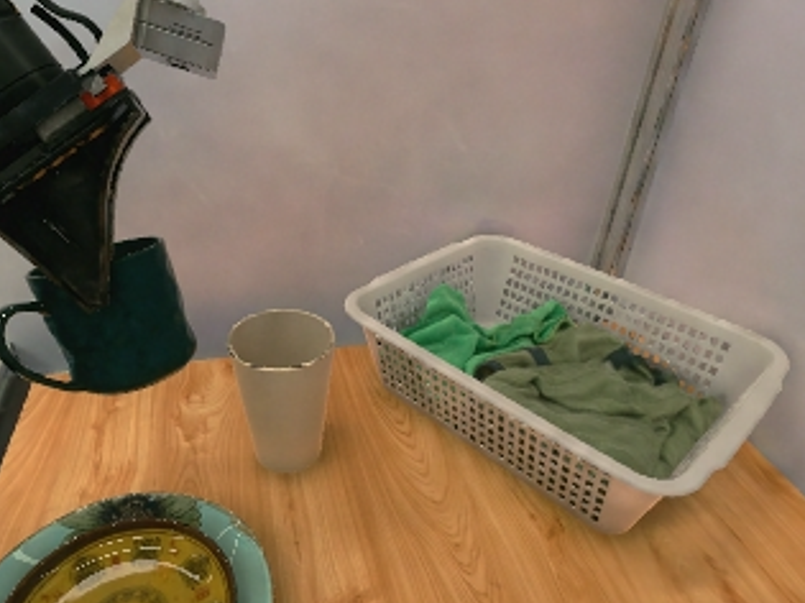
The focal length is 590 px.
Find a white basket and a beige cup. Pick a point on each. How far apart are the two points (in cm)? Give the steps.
White basket: at (755, 392), depth ≈ 48.4 cm
Beige cup: at (295, 389), depth ≈ 46.3 cm
Gap across the image ≈ 37.3 cm
Depth gap = 48.4 − 46.3 = 2.1 cm
Distance = √(gap across the image² + depth gap²) = √(37.3² + 2.1²) = 37.4 cm
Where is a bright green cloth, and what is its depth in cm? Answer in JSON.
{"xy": [443, 333], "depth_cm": 62.2}
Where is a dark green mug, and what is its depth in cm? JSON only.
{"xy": [152, 307], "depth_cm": 37.5}
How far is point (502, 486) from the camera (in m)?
0.530
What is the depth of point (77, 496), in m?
0.506
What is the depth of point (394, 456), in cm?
55.7
